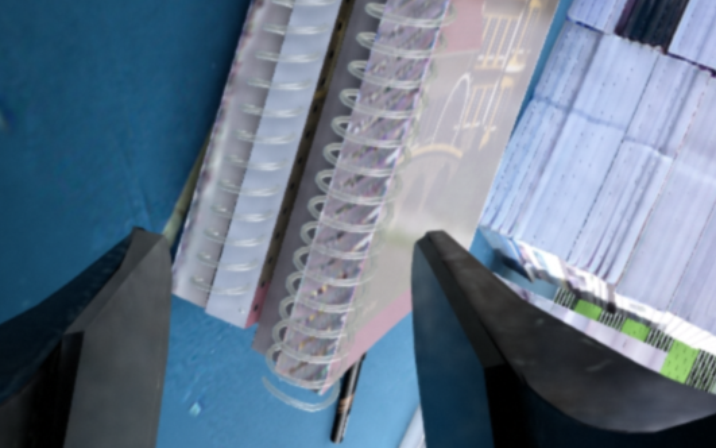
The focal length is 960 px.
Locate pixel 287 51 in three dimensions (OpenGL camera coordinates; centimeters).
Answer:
(-2.6, 6.4, -35.7)

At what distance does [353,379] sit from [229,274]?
336 mm

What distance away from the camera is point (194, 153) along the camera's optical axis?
374 mm

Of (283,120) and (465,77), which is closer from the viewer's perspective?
(283,120)

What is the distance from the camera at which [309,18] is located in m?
0.352

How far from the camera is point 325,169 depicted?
365 millimetres

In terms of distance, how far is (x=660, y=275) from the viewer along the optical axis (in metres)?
0.848

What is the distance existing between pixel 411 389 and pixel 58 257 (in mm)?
690

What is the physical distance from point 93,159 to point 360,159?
0.310 ft

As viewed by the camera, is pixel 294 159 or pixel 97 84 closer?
pixel 97 84

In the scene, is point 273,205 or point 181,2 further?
point 273,205

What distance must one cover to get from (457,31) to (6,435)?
11.67 inches

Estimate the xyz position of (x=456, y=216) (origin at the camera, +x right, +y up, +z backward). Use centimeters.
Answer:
(5.1, 0.4, -49.9)

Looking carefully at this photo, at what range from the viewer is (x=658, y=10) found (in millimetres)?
874

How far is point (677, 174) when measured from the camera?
2.815ft

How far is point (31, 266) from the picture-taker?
306mm

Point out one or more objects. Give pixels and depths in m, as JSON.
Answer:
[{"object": "spiral notebook", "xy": [298, 104], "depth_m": 0.358}, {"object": "black marker", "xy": [341, 408], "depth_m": 0.717}]

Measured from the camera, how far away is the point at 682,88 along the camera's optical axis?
2.837 ft
